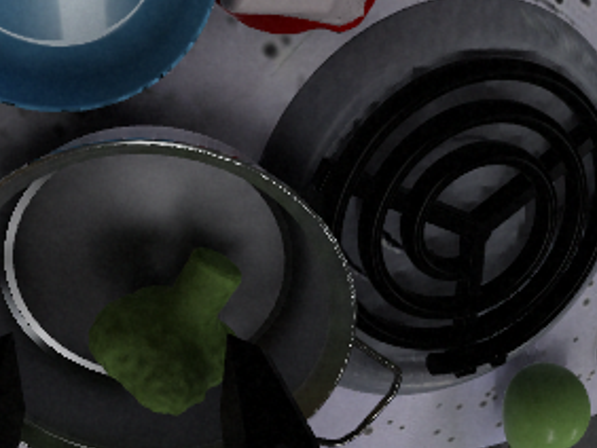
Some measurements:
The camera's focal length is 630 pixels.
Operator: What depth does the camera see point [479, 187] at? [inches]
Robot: about 7.4 in
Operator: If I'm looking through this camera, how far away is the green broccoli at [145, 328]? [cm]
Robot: about 14.3 cm
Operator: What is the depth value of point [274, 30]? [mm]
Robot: about 144 mm
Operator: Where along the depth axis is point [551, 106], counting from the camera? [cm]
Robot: about 18.2 cm
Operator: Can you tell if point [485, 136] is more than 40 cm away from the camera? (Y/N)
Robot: N
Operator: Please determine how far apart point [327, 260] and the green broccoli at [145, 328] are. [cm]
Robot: about 4.5 cm
